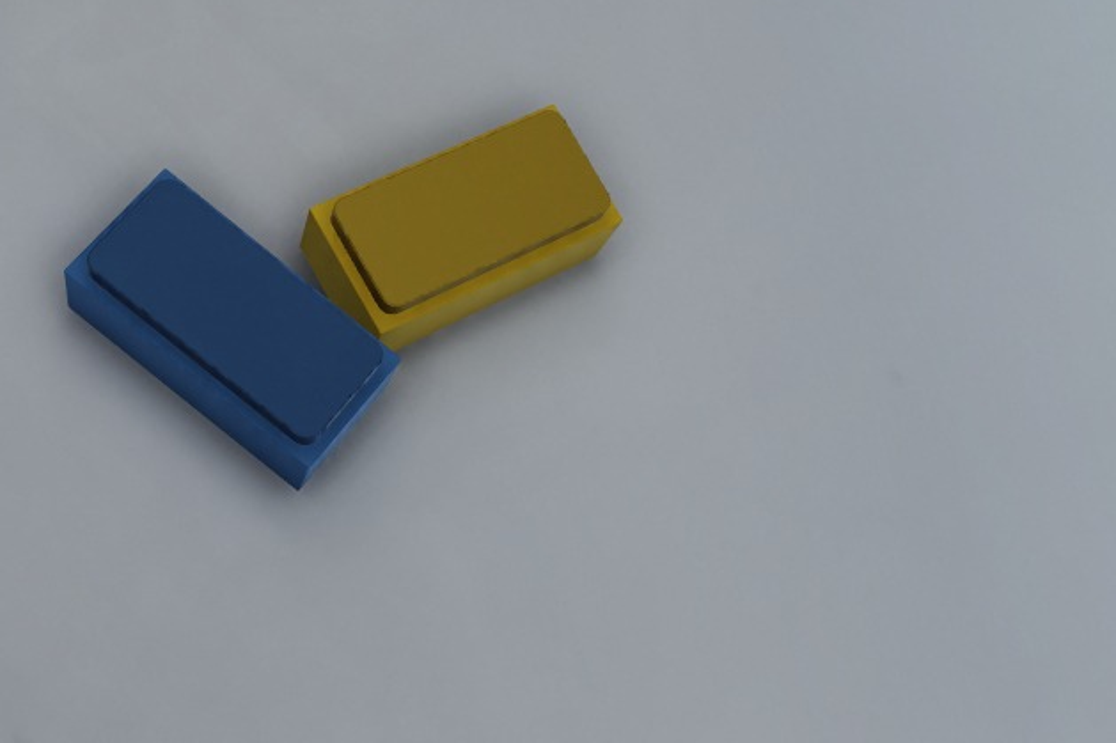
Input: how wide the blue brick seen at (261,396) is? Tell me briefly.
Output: Just about 3.6cm.
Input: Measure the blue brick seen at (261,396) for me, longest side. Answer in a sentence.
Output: It's 6.3cm long.
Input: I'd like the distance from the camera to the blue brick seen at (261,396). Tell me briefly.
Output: Close to 27.1cm.
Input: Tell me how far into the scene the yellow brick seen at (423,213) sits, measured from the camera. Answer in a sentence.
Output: The yellow brick seen at (423,213) sits about 28.8cm away.
